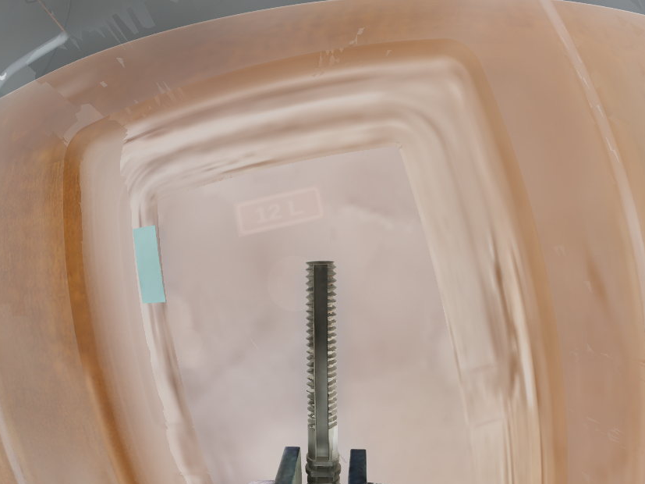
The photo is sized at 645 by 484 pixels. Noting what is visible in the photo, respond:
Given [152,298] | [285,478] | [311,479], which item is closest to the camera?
[285,478]

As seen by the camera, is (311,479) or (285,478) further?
(311,479)

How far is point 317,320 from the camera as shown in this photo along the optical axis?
0.16 m

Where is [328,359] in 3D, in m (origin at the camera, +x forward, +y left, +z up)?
(0.157, -0.002, -0.049)

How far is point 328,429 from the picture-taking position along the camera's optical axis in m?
0.15

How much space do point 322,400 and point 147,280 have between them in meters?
0.10

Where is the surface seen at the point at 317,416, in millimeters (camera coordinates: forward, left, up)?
(159, 3, -77)

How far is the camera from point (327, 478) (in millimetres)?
156

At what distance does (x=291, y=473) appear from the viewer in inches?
5.40

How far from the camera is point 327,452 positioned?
15.8 centimetres

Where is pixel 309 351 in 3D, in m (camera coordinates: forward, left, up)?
(0.159, 0.006, -0.046)

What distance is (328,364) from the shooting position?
15.7 centimetres

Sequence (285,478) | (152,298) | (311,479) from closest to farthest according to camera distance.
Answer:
(285,478), (311,479), (152,298)

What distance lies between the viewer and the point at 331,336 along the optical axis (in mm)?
159

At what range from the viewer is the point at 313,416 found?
0.510ft

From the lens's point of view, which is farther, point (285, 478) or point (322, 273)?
point (322, 273)

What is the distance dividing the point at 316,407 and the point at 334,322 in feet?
0.13

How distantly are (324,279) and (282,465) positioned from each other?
8.3cm

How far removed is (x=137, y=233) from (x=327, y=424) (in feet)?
0.42

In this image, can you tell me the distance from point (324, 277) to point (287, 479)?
0.09 meters

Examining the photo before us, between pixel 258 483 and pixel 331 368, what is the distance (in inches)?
2.32

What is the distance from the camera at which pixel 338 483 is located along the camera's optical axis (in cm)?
15.4
